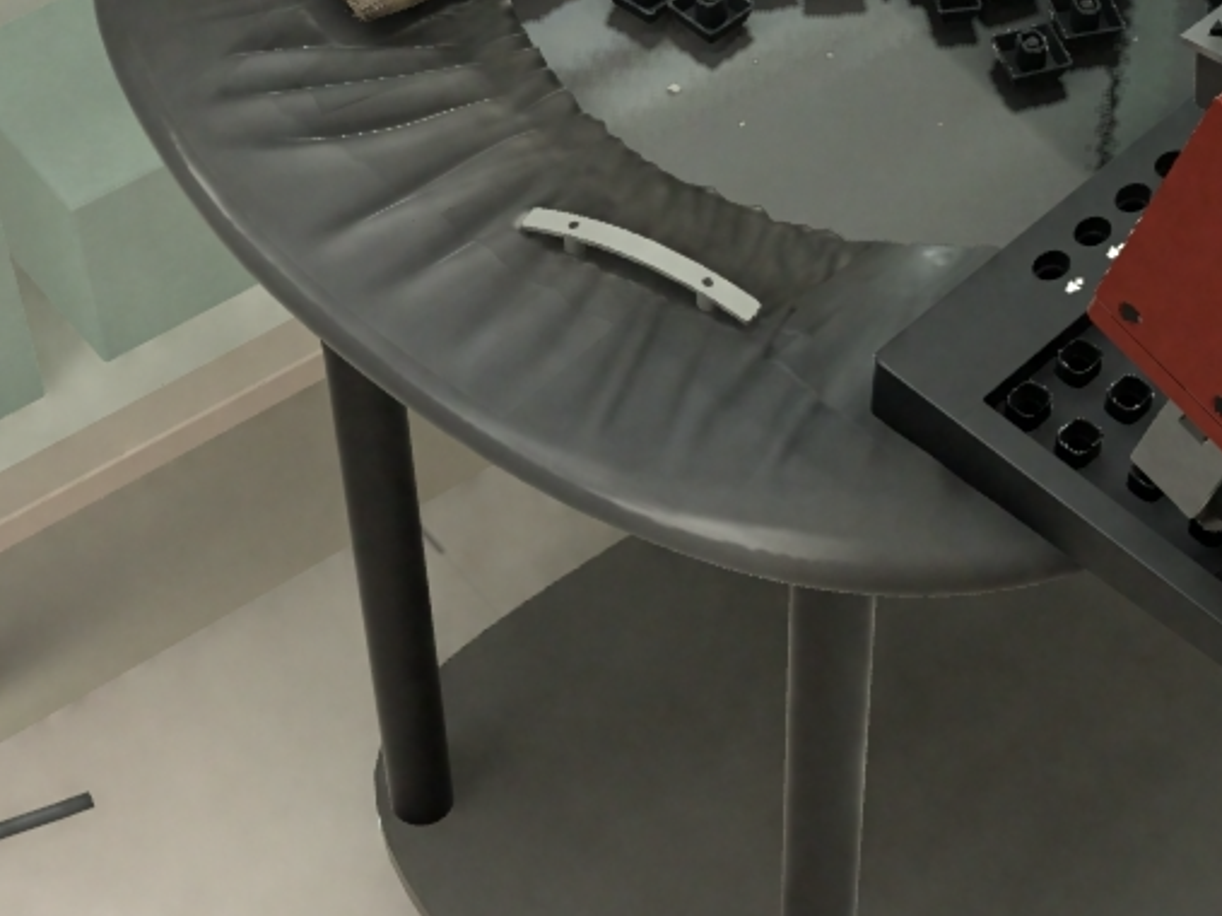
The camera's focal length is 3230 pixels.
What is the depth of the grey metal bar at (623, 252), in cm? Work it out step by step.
Actual size ≈ 6.7 cm
Opposite edges: (530, 212), (758, 310)
Size in pixels = √((758 − 530)² + (310 − 212)²) = 248 px
Distance = focal length × actual size / size in pixels = 3230 × 6.7 / 248 = 87.3 cm
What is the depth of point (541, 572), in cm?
133.3
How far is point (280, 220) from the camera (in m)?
0.841
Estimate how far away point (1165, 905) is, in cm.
120.2
